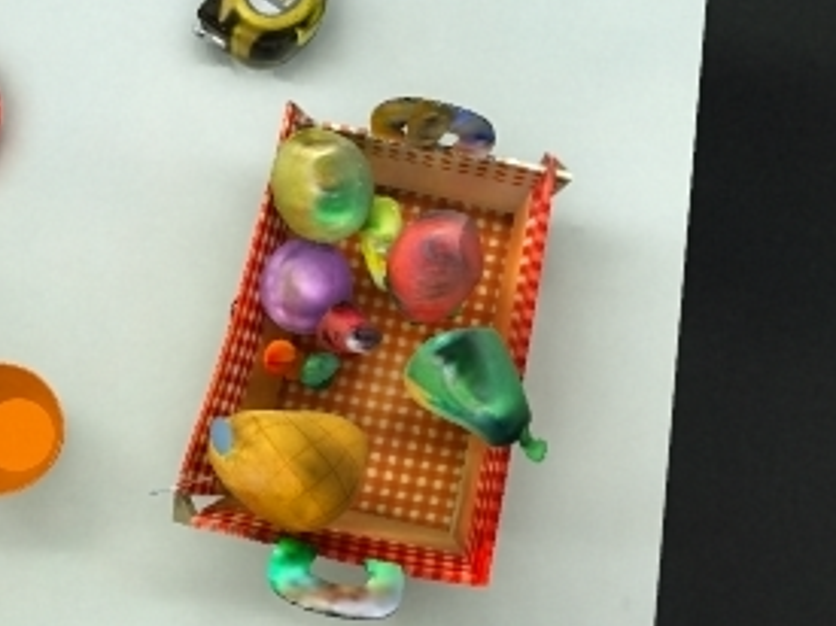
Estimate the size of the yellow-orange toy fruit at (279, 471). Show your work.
Physical size ≈ 8.5 cm
Opposite edges: (216, 471), (364, 471)
Size in pixels = 364 - 216 = 148 px
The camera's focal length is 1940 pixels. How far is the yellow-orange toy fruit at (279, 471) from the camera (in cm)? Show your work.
Depth = focal length × physical size / size in pixels = 1940 × 8.5 / 148 = 111.4 cm
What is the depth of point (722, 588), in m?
2.027
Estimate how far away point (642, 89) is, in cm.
130.7
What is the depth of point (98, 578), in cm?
122.3
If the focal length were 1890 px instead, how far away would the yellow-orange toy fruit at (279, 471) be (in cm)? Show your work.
Depth = focal length × physical size / size in pixels = 1890 × 8.5 / 148 = 108.5 cm
